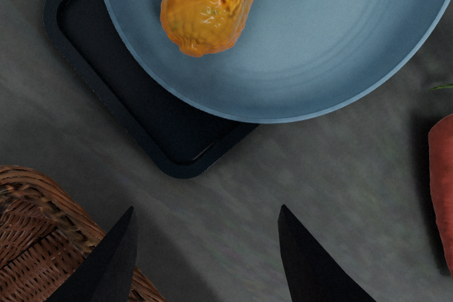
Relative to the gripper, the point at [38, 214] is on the left.
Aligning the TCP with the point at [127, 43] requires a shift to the left.
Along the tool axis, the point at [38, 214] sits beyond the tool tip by 48 mm.
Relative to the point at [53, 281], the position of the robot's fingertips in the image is higher.
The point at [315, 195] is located 125 mm from the end effector's fingertips.
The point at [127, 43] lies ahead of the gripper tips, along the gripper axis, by 101 mm.
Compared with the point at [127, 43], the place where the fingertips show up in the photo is lower.
